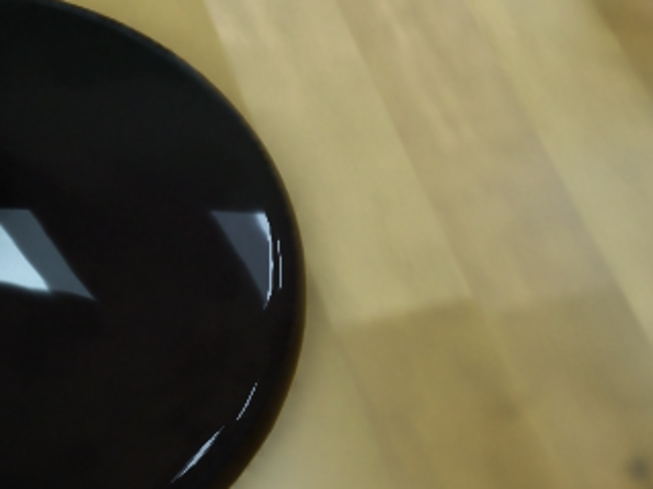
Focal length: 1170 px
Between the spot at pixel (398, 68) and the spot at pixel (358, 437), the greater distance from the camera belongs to the spot at pixel (398, 68).
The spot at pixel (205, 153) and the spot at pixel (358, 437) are 0.06 m apart.
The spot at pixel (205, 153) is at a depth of 0.20 m.
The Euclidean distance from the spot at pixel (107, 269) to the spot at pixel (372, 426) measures 0.05 m.
